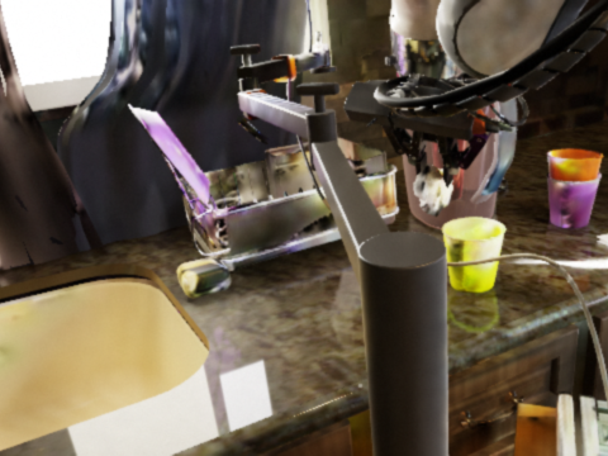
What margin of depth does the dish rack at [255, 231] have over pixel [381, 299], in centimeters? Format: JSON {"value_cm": 65.1}
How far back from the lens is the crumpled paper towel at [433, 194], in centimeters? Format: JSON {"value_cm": 70.3}
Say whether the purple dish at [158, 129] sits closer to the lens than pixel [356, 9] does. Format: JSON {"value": true}
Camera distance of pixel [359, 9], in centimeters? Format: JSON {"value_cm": 112.7}
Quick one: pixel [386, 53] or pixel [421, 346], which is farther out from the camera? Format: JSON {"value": "pixel [386, 53]"}
